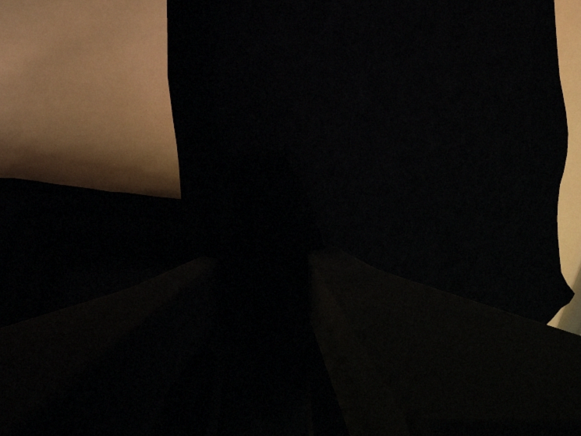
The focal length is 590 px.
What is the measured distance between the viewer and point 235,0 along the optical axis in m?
0.081

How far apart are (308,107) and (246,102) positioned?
0.037ft

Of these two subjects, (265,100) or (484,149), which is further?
(484,149)

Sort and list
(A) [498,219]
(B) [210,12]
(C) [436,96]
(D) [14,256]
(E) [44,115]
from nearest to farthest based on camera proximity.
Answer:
1. (B) [210,12]
2. (C) [436,96]
3. (A) [498,219]
4. (D) [14,256]
5. (E) [44,115]

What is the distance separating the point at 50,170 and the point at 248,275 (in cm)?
20.6

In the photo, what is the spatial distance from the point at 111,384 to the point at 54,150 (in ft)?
0.797

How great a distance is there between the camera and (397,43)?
0.103 metres

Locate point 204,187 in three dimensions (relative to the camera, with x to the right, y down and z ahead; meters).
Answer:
(-0.013, -0.005, 0.090)

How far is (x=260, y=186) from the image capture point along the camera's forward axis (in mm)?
85

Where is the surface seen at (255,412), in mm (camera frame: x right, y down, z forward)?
(-6, 36, 108)

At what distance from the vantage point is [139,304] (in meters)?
0.061

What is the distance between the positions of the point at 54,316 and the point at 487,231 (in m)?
0.105

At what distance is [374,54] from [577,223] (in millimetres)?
685

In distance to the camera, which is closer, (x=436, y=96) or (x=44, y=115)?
(x=436, y=96)

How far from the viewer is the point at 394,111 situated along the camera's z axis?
108 mm

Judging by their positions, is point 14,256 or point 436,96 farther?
point 14,256

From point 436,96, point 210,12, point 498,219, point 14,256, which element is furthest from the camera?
point 14,256

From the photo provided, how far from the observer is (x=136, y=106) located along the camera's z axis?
0.285 meters

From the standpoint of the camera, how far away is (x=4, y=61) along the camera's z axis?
24.1 centimetres

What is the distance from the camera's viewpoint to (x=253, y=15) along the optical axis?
83mm

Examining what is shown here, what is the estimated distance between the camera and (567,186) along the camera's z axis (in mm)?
647

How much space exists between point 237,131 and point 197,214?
0.016 metres

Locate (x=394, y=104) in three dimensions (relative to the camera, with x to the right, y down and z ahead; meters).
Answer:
(0.019, -0.021, 0.108)
